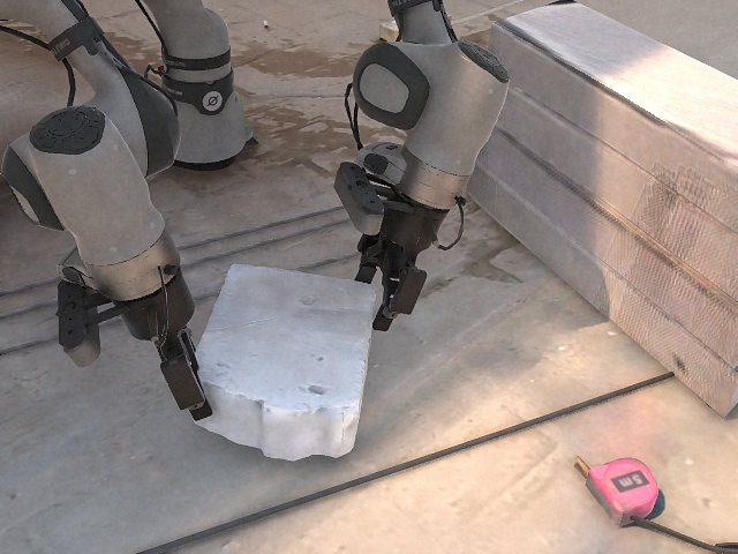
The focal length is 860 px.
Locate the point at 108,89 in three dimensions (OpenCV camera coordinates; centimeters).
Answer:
(-26.5, -19.1, 87.5)

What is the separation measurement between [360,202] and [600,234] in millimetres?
393

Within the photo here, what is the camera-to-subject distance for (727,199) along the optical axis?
985 millimetres

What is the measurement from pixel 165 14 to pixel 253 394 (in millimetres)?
692

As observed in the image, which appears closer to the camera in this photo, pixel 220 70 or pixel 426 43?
pixel 426 43

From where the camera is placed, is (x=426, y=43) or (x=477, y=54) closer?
(x=477, y=54)

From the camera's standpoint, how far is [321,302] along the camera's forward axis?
108.7 cm

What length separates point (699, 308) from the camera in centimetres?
105.1

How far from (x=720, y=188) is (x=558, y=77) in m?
0.313

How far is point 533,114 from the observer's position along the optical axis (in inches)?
50.28

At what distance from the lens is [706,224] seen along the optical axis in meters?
1.021

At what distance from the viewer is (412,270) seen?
1017 mm

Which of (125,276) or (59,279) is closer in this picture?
(125,276)

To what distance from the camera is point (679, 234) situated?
106.3 centimetres

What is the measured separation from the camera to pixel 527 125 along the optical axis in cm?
129.5

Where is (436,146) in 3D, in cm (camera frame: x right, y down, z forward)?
(7.6, -14.8, 97.4)

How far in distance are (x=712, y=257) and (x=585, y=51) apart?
37.7cm
